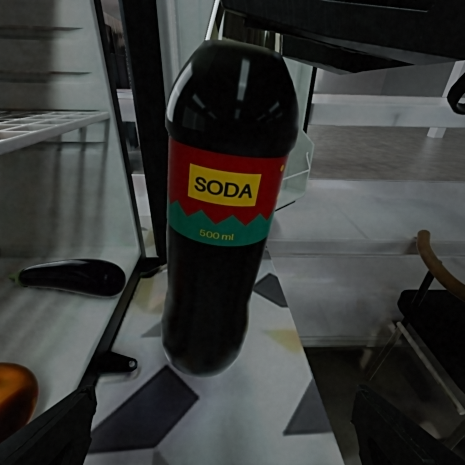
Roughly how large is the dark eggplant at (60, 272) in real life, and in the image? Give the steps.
Physical span ≈ 14.5 cm
Edges: (23, 268), (126, 281)
Span in pixels = √((126 − 23)² + (281 − 268)²) = 104 px
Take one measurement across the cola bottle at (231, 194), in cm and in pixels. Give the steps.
Physical span ≈ 5.5 cm
Edges: (167, 178), (276, 206)
Span in pixels = √((276 − 167)² + (206 − 178)²) = 113 px
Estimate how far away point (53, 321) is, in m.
0.308
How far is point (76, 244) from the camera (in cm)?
41.8
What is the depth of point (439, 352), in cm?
72.3
